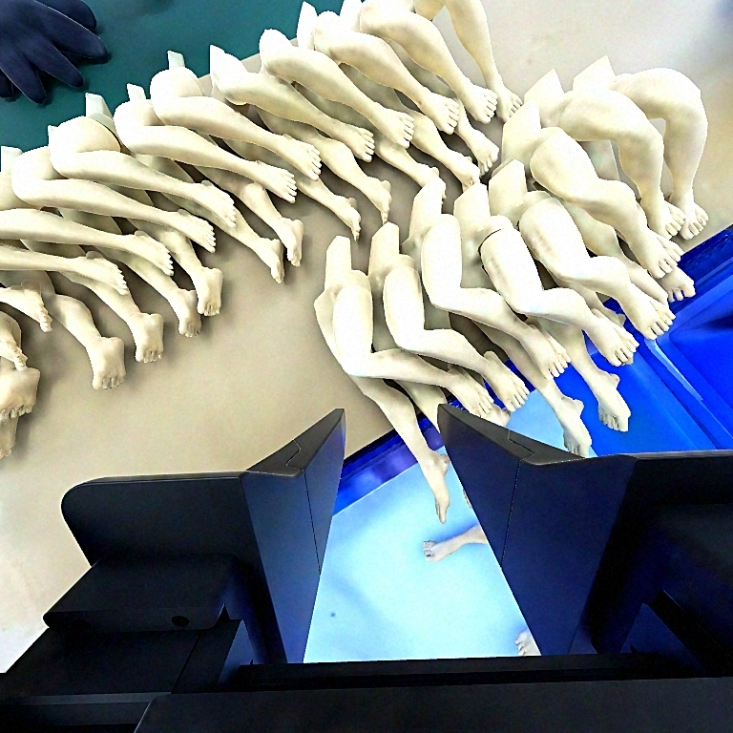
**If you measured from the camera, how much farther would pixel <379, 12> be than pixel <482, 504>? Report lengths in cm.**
With pixel <482, 504> set to zero depth, pixel <379, 12> sits at 8.5 centimetres.

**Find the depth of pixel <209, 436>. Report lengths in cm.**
The camera is separated from pixel <209, 436> by 18.5 centimetres.

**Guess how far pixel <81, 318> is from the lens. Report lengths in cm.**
Along the camera's viewing axis, pixel <81, 318> is 18.5 centimetres out.

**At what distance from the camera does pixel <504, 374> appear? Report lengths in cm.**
The estimated depth of pixel <504, 374> from the camera is 16.2 centimetres.

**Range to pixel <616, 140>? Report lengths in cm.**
The camera depth at pixel <616, 140> is 15.0 centimetres.

